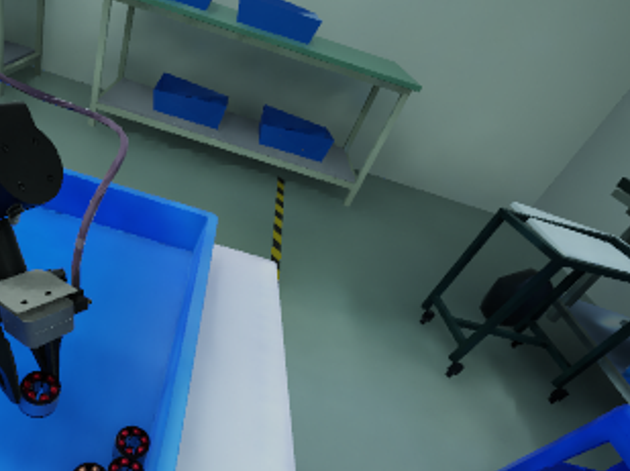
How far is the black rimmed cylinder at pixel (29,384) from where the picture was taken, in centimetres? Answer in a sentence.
In camera coordinates, the black rimmed cylinder at pixel (29,384) has a depth of 33.3 cm.
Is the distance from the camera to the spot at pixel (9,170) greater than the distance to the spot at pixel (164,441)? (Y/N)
N.
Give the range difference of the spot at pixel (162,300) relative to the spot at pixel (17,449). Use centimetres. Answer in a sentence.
The front-to-back separation from the spot at pixel (17,449) back to the spot at pixel (162,300) is 27.3 cm.
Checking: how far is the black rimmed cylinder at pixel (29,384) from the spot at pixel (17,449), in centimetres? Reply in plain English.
Straight-line distance, the black rimmed cylinder at pixel (29,384) to the spot at pixel (17,449): 8.6 cm.
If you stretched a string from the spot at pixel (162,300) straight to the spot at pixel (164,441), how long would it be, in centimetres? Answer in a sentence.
The direct distance between the spot at pixel (162,300) and the spot at pixel (164,441) works out to 29.4 cm.
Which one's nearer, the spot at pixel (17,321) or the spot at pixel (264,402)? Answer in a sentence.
Looking at the spot at pixel (17,321) and the spot at pixel (264,402), what sits nearer the lens is the spot at pixel (17,321).
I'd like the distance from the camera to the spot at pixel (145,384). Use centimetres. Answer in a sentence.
Seen from the camera, the spot at pixel (145,384) lies at a depth of 49.1 cm.
